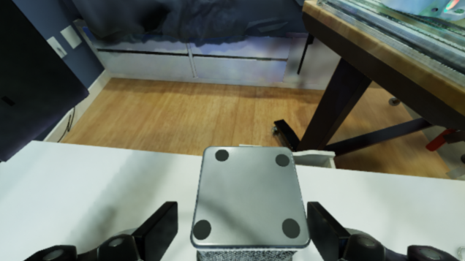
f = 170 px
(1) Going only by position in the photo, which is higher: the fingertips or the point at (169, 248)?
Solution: The fingertips are higher in the photo.
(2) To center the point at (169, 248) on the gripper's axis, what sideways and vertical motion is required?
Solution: The gripper should go 7.8 cm to the left and 7.0 cm down.
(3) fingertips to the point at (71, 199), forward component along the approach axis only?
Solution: 8.3 cm or so.
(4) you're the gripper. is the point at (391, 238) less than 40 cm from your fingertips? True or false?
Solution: true
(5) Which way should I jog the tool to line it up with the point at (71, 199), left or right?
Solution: The point at (71, 199)? left.
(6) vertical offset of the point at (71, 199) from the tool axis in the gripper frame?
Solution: The up/down move of the end effector in its own frame that lines it up with the point at (71, 199) is 3.0 cm down.
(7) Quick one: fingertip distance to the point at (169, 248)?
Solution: Close to 11.7 cm.
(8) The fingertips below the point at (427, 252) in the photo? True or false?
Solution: False.
